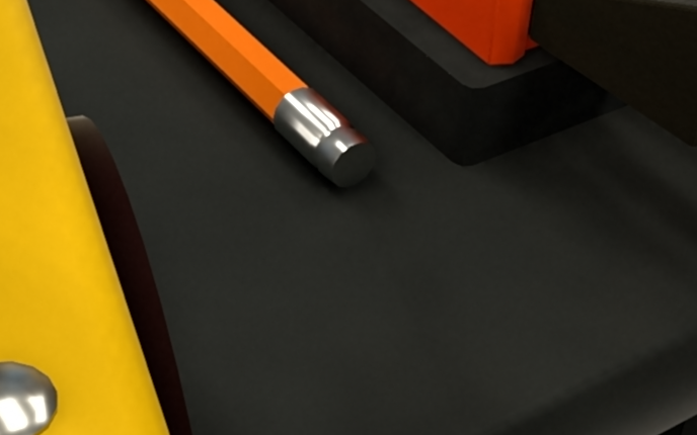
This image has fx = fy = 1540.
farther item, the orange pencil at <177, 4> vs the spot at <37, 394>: orange pencil at <177, 4>
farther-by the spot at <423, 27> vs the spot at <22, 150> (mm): 96
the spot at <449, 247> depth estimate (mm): 190
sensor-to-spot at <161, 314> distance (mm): 111
